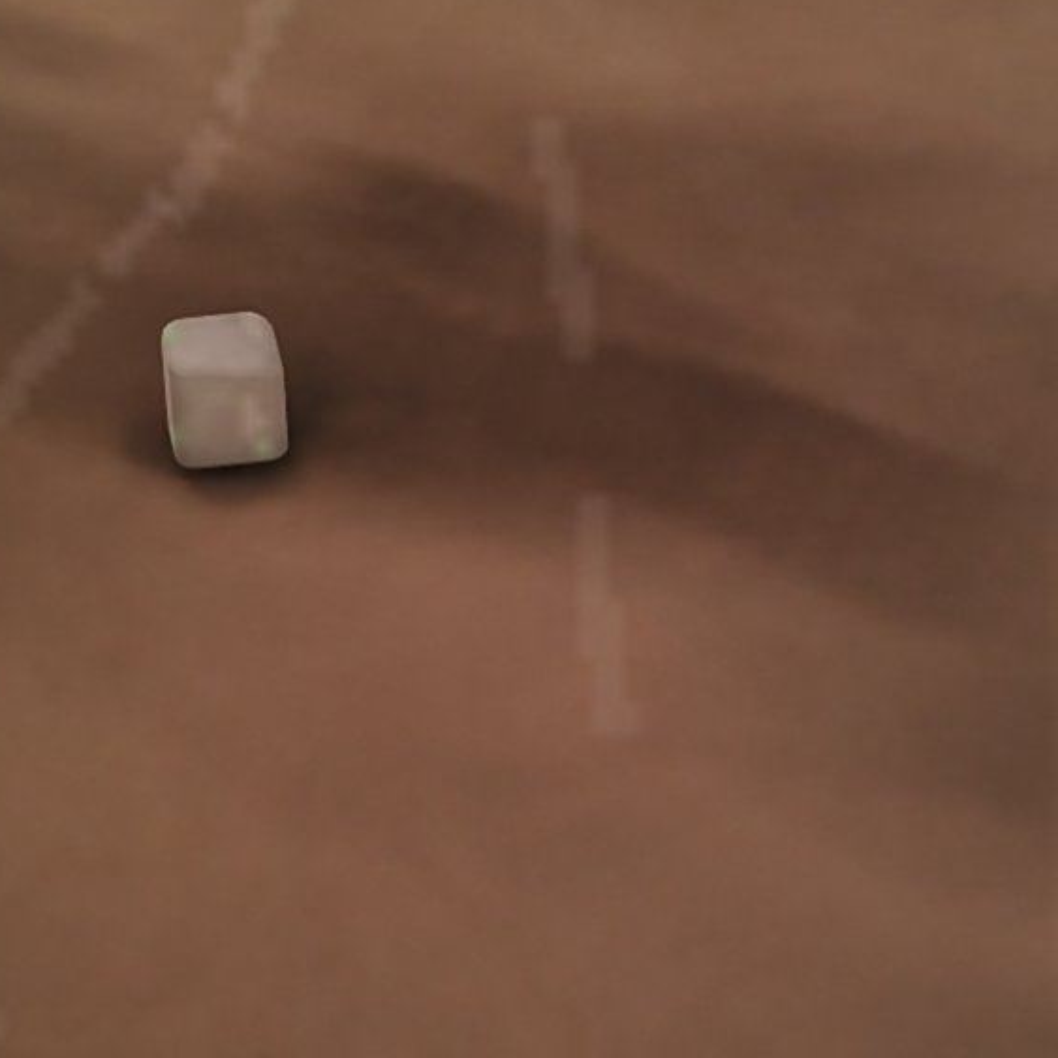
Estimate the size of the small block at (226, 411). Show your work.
Physical size: about 3.3 cm
Endpoints: (218, 316), (231, 465)
Size in the image = sqrt((231 - 218)^2 + (465 - 316)^2) = 150 px
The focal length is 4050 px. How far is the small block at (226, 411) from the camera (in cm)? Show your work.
Distance = focal length * physical size / size in the image = 4050 * 3.3 / 150 = 89.1 cm
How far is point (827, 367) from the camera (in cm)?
92.3
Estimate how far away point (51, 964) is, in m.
0.729
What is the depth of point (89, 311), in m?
0.962
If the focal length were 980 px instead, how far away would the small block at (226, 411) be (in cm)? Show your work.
Distance = focal length * physical size / size in the image = 980 * 3.3 / 150 = 21.6 cm
